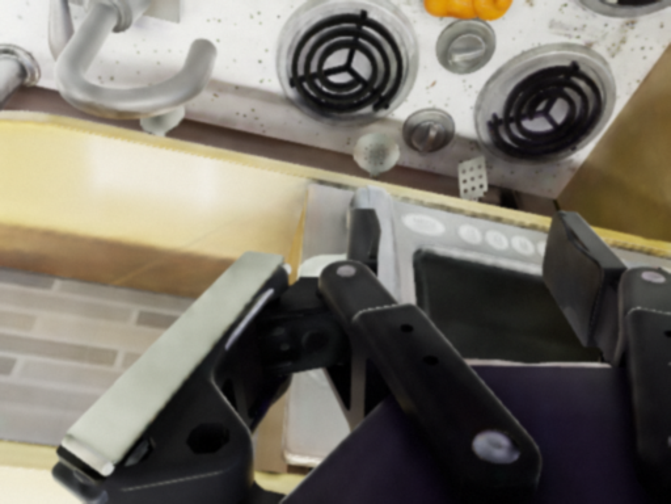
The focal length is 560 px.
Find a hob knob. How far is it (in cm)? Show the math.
Location: (460, 55)
Endpoints: (447, 51), (484, 51)
Size in the image = 484 - 447 = 37 px
True size ≈ 3.3 cm
Depth = focal length * true size / size in the image = 560 * 3.3 / 37 = 49.9 cm
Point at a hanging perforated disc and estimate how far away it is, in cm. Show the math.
Location: (388, 164)
Endpoints: (361, 137), (391, 167)
Size in the image = sqrt((391 - 361)^2 + (167 - 137)^2) = 42 px
True size ≈ 4.1 cm
Depth = focal length * true size / size in the image = 560 * 4.1 / 42 = 54.7 cm
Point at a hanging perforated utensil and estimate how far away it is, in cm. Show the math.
Location: (469, 197)
Endpoints: (458, 180), (486, 178)
Size in the image = sqrt((486 - 458)^2 + (180 - 178)^2) = 28 px
True size ≈ 2.6 cm
Depth = focal length * true size / size in the image = 560 * 2.6 / 28 = 52.0 cm
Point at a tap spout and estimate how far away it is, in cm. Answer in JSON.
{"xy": [93, 100], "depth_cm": 34.4}
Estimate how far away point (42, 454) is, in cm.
18.9
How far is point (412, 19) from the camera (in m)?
0.498
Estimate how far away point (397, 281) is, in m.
0.240
